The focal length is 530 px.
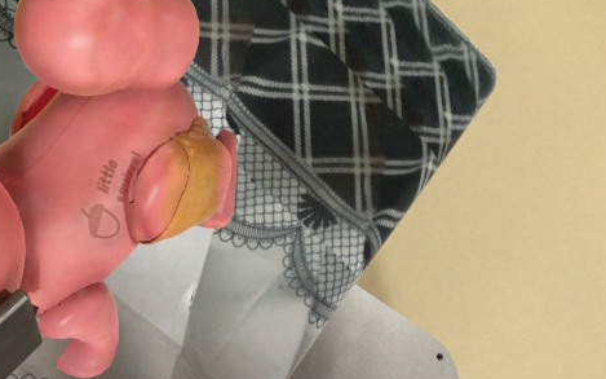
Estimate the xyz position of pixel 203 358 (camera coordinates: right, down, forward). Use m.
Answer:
(-0.068, 0.115, 0.358)

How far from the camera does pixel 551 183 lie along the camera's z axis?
153.8 cm

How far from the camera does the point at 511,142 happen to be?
1511 mm

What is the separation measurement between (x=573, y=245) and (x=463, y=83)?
1225 millimetres

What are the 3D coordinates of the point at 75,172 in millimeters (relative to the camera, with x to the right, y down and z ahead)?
(-75, -5, 171)

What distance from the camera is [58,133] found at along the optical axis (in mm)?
173

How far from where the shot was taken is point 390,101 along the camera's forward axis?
17.95 inches

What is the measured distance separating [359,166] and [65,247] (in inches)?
11.64

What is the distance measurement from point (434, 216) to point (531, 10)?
0.75m

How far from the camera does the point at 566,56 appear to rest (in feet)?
5.44

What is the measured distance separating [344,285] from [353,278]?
0.037 feet

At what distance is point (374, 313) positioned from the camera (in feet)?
2.80

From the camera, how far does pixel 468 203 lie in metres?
1.42

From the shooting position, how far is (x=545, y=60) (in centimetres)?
162.3

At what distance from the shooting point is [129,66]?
0.16 meters

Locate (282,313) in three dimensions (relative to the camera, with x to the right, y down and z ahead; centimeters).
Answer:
(-1.6, 9.0, 38.5)

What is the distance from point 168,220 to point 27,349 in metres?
0.07
